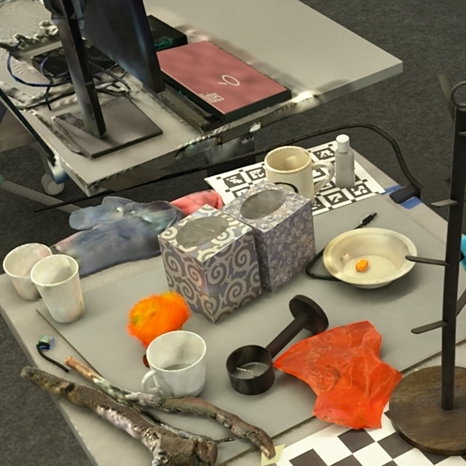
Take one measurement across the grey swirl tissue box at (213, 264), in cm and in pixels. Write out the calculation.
Actual size ≈ 17.3 cm
Edges: (184, 218), (240, 306)
Size in the image = sqrt((240 - 184)^2 + (306 - 218)^2) = 104 px
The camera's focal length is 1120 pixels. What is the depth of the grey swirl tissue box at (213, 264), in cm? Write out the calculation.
Depth = focal length * actual size / size in the image = 1120 * 17.3 / 104 = 186.3 cm
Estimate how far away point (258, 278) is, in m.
1.856
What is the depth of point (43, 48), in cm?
272.5
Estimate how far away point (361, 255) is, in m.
1.931
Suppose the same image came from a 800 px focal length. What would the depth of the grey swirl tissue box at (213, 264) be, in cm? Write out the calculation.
Depth = focal length * actual size / size in the image = 800 * 17.3 / 104 = 133.1 cm
